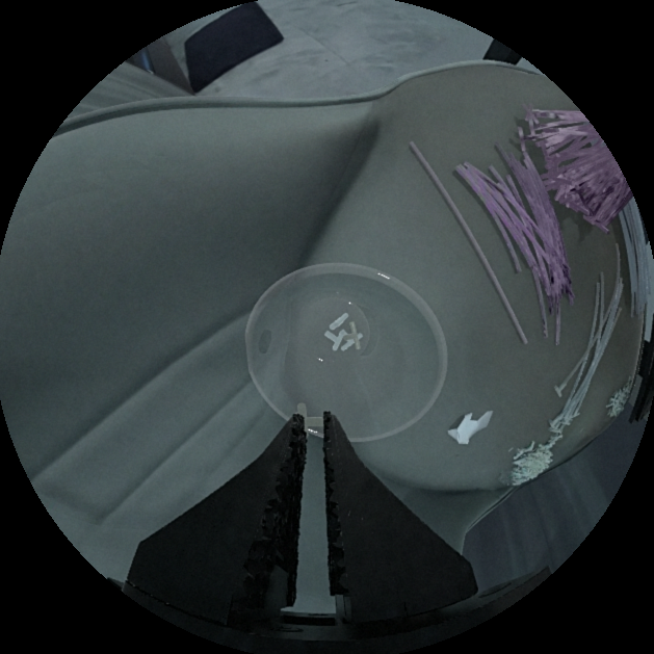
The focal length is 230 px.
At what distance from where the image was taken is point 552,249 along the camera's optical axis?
92 mm

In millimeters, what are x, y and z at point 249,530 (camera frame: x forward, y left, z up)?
(28, 14, -36)

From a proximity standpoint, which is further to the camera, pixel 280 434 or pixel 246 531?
pixel 280 434

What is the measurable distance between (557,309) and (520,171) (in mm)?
102

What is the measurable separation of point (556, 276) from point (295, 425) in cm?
18.3

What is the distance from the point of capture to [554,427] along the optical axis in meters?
0.135

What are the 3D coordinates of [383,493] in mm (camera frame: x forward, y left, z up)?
(39, -12, -35)

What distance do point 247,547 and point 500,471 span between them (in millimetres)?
282

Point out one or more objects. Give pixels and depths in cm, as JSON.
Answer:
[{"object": "clear bowl", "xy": [408, 389], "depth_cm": 12.8}, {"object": "long thin rod", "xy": [464, 225], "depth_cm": 11.3}, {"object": "white paper scrap", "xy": [468, 432], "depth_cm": 16.0}]

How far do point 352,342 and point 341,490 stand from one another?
0.119 metres

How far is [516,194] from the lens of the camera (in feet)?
0.314

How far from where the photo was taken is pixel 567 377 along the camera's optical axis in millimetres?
121

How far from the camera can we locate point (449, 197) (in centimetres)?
10.9

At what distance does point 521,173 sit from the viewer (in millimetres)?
87

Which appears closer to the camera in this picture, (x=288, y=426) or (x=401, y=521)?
(x=401, y=521)

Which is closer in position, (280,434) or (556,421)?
(280,434)

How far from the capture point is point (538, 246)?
0.316 ft

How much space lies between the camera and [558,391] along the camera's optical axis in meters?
0.125
